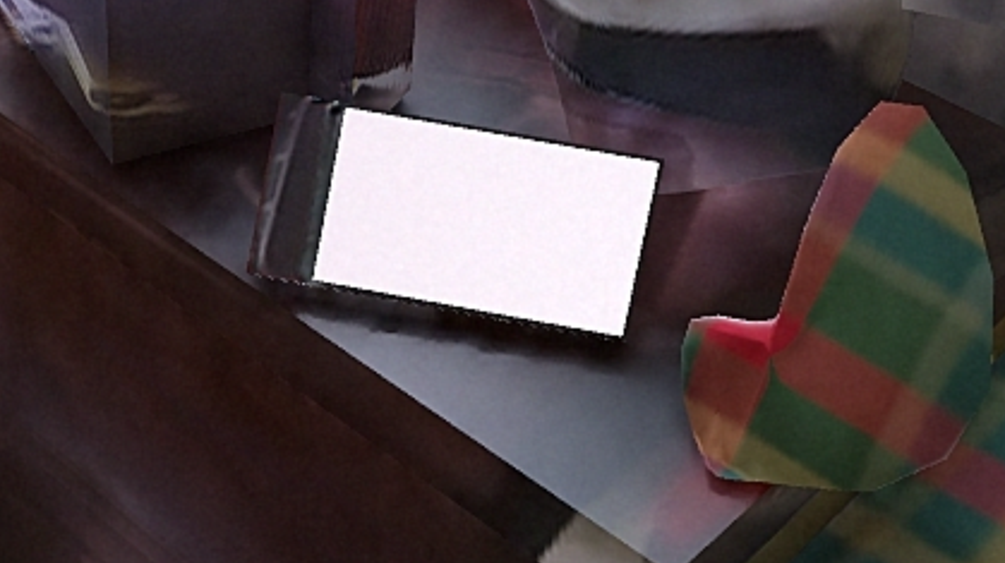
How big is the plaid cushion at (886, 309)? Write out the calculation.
Actual span ≈ 12.7 cm
Opposite edges: (742, 478), (975, 206)
Apparent span = √((975 − 742)² + (478 − 206)²) = 358 px
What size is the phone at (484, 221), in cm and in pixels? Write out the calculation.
Actual span ≈ 14.8 cm
Opposite edges: (264, 181), (644, 251)
Apparent span = √((644 − 264)² + (251 − 181)²) = 386 px
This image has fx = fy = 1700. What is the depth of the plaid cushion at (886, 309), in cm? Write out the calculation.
Distance from the camera = focal length × actual span / apparent span = 1700 × 12.7 / 358 = 60.3 cm
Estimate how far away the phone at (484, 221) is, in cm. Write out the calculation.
Distance from the camera = focal length × actual span / apparent span = 1700 × 14.8 / 386 = 65.2 cm
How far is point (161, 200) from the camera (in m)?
0.693
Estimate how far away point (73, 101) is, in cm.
73.2
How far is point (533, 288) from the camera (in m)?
0.643
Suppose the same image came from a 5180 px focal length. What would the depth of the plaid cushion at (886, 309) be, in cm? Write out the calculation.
Distance from the camera = focal length × actual span / apparent span = 5180 × 12.7 / 358 = 183.8 cm
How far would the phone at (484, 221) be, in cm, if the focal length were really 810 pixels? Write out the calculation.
Distance from the camera = focal length × actual span / apparent span = 810 × 14.8 / 386 = 31.1 cm
